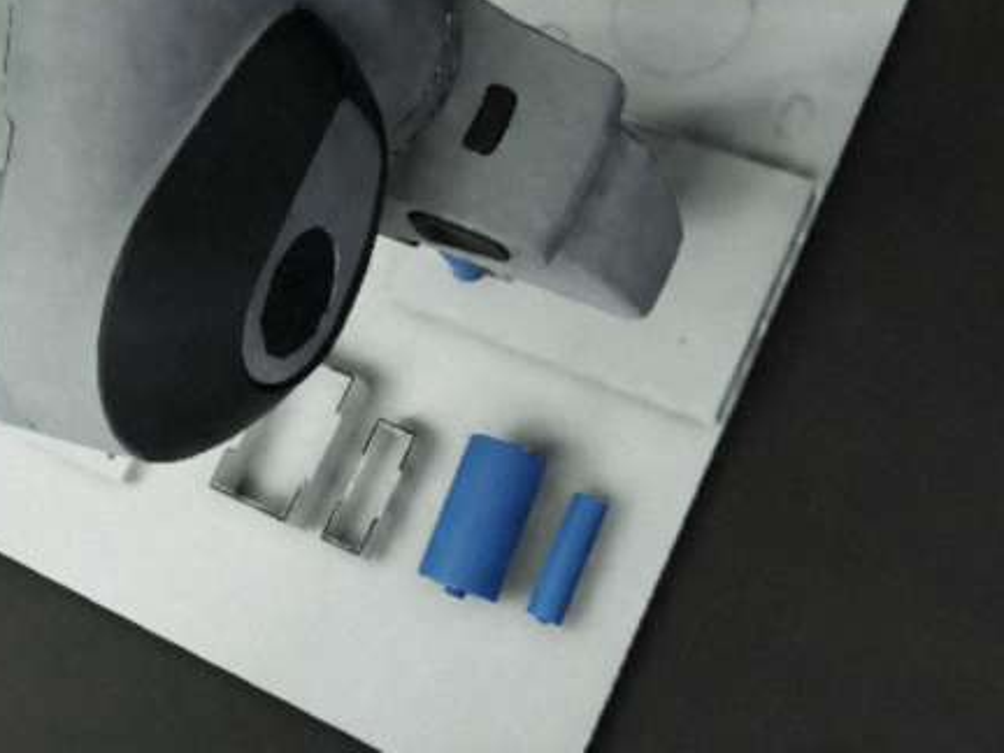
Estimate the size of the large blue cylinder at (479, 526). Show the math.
Physical span: about 6.2 cm
Opposite edges: (453, 596), (512, 443)
Span in pixels = sqrt((512 - 453)^2 + (596 - 443)^2) = 164 px
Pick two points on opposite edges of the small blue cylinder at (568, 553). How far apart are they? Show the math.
Physical span: about 5.1 cm
Opposite edges: (541, 622), (591, 497)
Span in pixels = sqrt((591 - 541)^2 + (622 - 497)^2) = 135 px
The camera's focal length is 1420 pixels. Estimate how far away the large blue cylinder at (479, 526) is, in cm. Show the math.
Distance from the camera = focal length * physical span / span in pixels = 1420 * 6.2 / 164 = 53.7 cm
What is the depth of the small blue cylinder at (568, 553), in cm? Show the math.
Distance from the camera = focal length * physical span / span in pixels = 1420 * 5.1 / 135 = 53.6 cm
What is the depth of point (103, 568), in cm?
59.9
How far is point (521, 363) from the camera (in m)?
0.585
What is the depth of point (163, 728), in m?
0.577
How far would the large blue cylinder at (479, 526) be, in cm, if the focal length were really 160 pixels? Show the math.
Distance from the camera = focal length * physical span / span in pixels = 160 * 6.2 / 164 = 6.0 cm
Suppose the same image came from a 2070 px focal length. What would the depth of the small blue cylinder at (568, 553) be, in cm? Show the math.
Distance from the camera = focal length * physical span / span in pixels = 2070 * 5.1 / 135 = 78.2 cm
